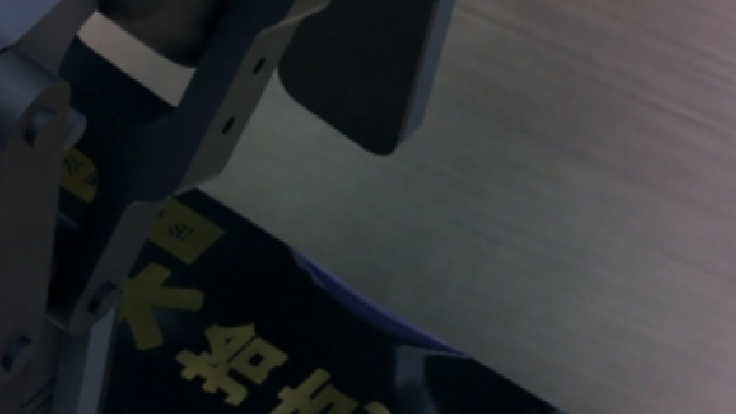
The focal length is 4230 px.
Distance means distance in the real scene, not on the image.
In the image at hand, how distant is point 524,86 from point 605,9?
2.4 cm

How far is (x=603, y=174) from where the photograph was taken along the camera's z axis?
705 millimetres

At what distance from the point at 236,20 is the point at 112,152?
0.99 inches

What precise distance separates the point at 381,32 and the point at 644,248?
108mm

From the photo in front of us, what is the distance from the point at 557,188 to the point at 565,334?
0.032m

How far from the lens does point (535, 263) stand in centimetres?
69.0

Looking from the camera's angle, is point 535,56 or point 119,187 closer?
point 119,187

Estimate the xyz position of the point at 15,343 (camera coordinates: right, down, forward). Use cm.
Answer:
(-4.4, 1.7, 52.2)

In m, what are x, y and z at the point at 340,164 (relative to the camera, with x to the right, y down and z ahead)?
(-0.005, -0.007, 0.702)

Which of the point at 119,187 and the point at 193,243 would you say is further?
the point at 193,243

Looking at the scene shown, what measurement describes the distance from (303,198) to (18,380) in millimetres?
150

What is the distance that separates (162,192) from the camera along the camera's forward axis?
20.68 inches

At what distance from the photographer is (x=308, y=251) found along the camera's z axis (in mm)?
688

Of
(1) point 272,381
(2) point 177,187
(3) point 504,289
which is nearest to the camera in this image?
(2) point 177,187

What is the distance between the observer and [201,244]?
64.4cm

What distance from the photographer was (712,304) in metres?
0.687

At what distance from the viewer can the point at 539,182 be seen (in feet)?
2.304

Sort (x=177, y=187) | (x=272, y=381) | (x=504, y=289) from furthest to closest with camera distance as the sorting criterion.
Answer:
1. (x=504, y=289)
2. (x=272, y=381)
3. (x=177, y=187)

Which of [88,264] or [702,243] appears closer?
[88,264]

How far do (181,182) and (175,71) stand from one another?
0.191 metres

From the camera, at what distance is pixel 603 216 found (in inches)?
27.48

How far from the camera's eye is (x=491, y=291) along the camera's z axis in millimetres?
685

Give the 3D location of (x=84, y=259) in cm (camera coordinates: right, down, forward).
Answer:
(-3.6, 0.7, 53.2)
